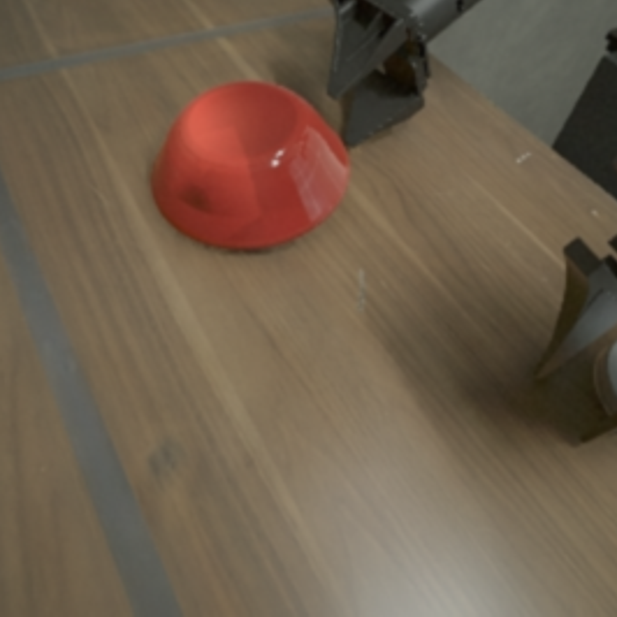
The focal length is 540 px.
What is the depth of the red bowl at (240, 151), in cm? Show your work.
True size ≈ 13.7 cm
Opposite edges: (184, 233), (311, 106)
Size in pixels = √((311 − 184)² + (233 − 106)²) = 180 px
Distance from the camera = focal length × true size ÷ size in pixels = 540 × 13.7 ÷ 180 = 41.1 cm
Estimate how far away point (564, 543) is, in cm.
29.5
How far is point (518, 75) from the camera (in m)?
1.402
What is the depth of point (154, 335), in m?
0.353
